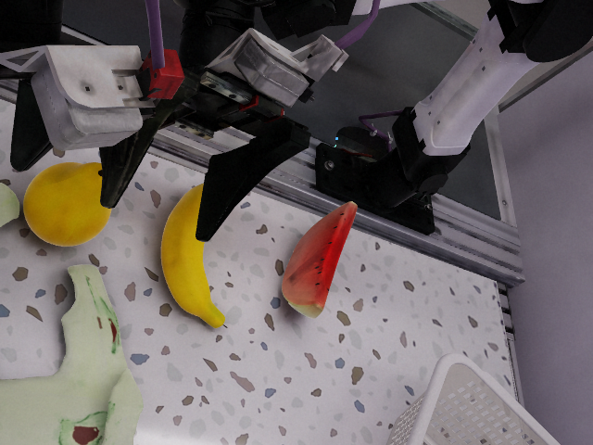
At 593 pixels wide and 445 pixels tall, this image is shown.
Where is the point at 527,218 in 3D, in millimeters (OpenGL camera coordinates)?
(347, 6, -1260)

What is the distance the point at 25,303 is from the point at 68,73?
0.384 m

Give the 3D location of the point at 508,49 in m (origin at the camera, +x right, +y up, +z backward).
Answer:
(0.199, 0.163, -0.792)

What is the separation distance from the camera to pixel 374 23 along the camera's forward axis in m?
1.278

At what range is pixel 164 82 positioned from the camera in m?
0.415

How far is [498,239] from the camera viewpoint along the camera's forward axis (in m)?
1.229

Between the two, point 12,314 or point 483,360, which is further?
point 483,360

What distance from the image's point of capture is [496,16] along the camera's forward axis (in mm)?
812

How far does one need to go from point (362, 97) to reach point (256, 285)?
38.7 cm

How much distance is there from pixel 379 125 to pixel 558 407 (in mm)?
447

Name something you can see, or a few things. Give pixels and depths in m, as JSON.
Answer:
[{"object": "yellow banana", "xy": [196, 300], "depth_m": 0.804}, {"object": "yellow pear", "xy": [70, 219], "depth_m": 0.728}, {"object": "red watermelon slice", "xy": [313, 282], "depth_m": 0.873}, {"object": "white plastic basket", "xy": [428, 433], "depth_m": 0.947}]

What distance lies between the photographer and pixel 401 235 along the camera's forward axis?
1.104 meters

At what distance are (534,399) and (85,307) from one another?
672 mm

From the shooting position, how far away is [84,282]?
0.750 m

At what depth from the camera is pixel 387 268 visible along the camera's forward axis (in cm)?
104.8

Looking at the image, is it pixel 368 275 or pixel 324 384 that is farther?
pixel 368 275

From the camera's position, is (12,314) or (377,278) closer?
(12,314)

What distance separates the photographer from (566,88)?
1279 millimetres
